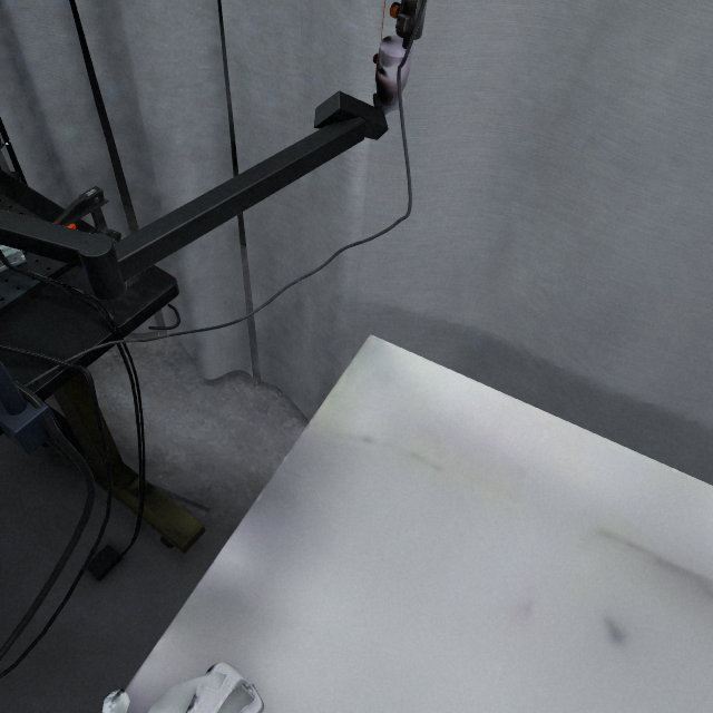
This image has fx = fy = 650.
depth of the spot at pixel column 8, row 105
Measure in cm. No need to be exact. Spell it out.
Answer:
One hundred forty-two centimetres.
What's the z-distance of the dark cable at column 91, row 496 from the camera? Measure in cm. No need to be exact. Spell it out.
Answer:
Ninety-two centimetres.
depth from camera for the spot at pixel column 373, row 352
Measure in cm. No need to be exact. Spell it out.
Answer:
One hundred two centimetres.
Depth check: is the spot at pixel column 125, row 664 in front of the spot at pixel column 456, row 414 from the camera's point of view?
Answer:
No.
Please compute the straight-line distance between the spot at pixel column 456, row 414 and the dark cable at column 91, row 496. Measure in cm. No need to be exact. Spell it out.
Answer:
Fifty-three centimetres.
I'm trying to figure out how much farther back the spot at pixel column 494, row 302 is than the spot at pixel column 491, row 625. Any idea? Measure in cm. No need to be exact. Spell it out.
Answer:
Fifty-three centimetres.
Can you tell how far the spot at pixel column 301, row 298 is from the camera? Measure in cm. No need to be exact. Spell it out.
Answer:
One hundred forty-six centimetres.
